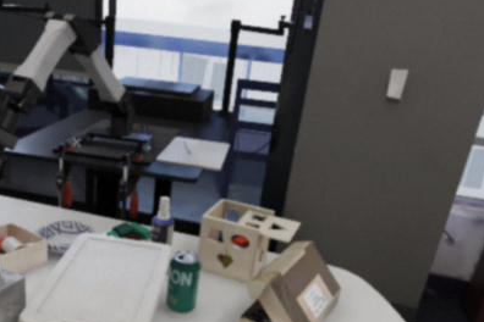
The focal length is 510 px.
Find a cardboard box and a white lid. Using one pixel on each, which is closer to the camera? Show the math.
Cardboard box: at (289, 310), depth: about 95.4 cm
White lid: at (120, 311), depth: about 84.9 cm
Compare the depths: 84.9 < 95.4
Answer: white lid
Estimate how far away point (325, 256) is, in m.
2.457
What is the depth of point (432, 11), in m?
1.981
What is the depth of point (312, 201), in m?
2.374
